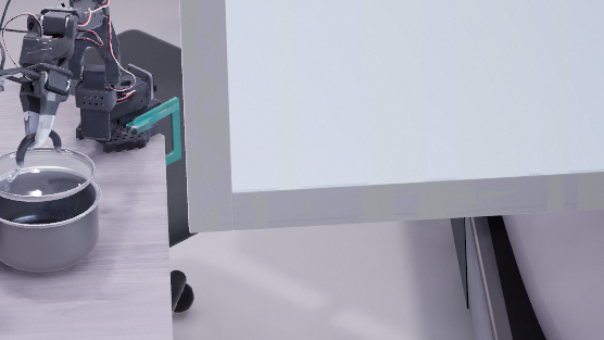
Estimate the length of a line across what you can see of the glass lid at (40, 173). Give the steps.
Real span ≈ 8.7 cm
Endpoints: (19, 145), (58, 198)
Span in the image = sqrt((58 - 19)^2 + (198 - 145)^2) = 66 px
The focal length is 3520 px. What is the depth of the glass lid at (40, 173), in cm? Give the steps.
Distance from the camera = focal length * real span / span in the image = 3520 * 8.7 / 66 = 464.0 cm
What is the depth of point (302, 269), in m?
5.95
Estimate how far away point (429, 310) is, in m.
5.82
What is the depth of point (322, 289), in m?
5.89
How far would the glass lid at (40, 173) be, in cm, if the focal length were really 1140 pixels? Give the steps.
Distance from the camera = focal length * real span / span in the image = 1140 * 8.7 / 66 = 150.3 cm
